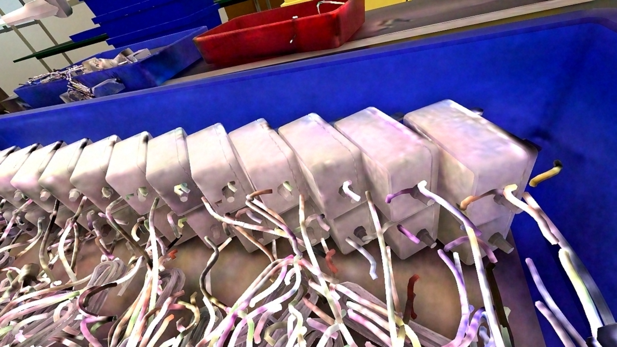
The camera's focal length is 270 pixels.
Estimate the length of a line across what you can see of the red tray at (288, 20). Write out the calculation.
Actual size ≈ 39.1 cm
Edge pixels: (192, 40), (364, 19)
Size in the image = √((364 - 192)² + (40 - 19)²) = 173 px
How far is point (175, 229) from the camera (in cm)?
17.3
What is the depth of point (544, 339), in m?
0.114
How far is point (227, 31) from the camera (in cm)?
72.1
